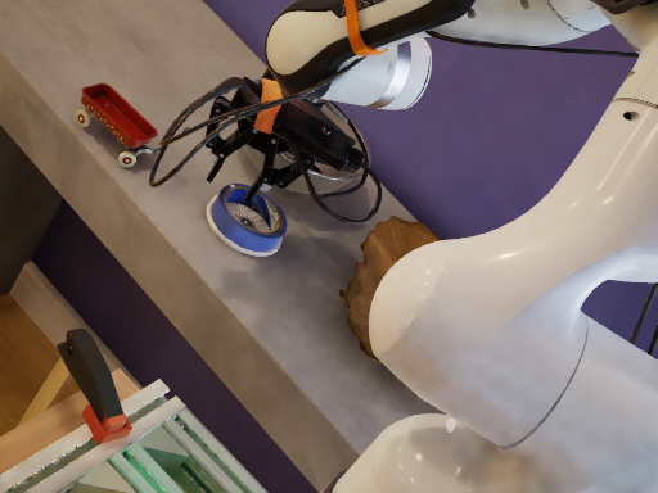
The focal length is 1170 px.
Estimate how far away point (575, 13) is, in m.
0.996
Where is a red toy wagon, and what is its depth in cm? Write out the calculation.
Pixel: (138, 127)
Opposite edges: (82, 93), (144, 152)
Apparent size = √((144 − 82)² + (152 − 93)²) = 86 px
Physical size ≈ 10.2 cm
Depth = focal length × physical size / apparent size = 1170 × 10.2 / 86 = 138.8 cm
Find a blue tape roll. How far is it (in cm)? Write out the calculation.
Pixel: (221, 221)
Opposite edges: (217, 197), (279, 238)
Apparent size = √((279 − 217)² + (238 − 197)²) = 74 px
Physical size ≈ 9.1 cm
Depth = focal length × physical size / apparent size = 1170 × 9.1 / 74 = 143.9 cm
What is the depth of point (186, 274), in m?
1.364
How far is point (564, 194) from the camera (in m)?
0.794
